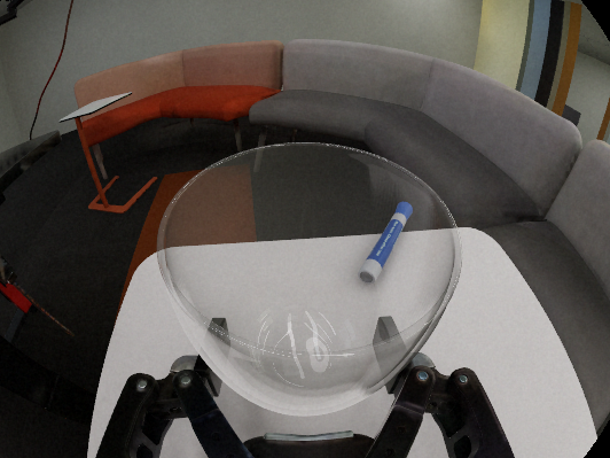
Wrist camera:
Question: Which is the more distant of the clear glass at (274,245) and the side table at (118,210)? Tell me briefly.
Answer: The side table is more distant.

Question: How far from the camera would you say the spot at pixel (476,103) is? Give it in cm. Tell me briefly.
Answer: I'd estimate 101 centimeters.

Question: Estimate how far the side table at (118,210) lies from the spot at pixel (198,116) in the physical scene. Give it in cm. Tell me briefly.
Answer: Just about 78 centimeters.

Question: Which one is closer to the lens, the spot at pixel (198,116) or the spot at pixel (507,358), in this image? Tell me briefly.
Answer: The spot at pixel (507,358) is closest.

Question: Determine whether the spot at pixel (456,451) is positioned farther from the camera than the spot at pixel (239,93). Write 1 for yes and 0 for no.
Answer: 0

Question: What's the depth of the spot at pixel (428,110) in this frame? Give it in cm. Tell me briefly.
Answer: About 145 centimeters from the camera.

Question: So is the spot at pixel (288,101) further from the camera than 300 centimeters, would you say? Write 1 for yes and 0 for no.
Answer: 0

